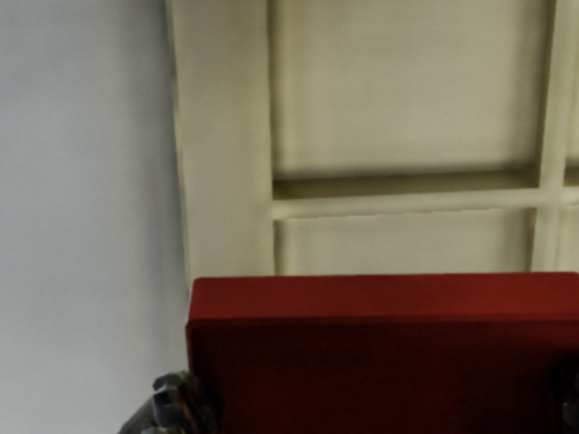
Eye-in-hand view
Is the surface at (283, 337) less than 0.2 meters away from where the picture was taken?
yes

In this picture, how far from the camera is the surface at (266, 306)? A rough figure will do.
I'd say 9 centimeters.

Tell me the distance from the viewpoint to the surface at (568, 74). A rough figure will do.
Approximately 14 centimeters.

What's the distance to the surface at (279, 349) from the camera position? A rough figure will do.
Roughly 9 centimeters from the viewpoint.

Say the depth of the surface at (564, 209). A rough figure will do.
15 centimeters or so.

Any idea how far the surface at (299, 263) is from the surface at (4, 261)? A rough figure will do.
approx 3 centimeters

